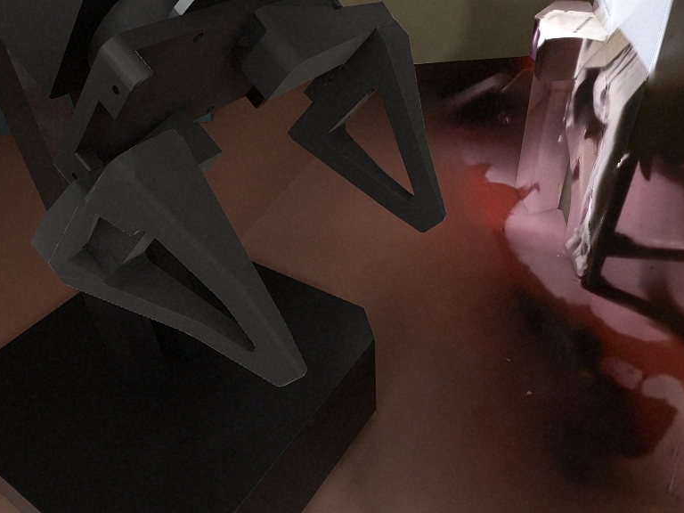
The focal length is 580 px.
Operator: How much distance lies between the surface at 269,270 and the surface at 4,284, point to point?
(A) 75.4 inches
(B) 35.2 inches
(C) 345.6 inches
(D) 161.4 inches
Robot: (B)
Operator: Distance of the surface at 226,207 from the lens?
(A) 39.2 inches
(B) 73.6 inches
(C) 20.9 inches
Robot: (B)
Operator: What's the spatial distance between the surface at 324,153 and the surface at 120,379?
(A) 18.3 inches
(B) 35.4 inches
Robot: (B)
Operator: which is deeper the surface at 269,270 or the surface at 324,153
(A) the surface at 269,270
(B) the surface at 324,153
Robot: (A)
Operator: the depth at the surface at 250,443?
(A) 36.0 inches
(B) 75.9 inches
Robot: (A)
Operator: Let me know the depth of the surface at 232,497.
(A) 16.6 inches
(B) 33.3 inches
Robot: (B)
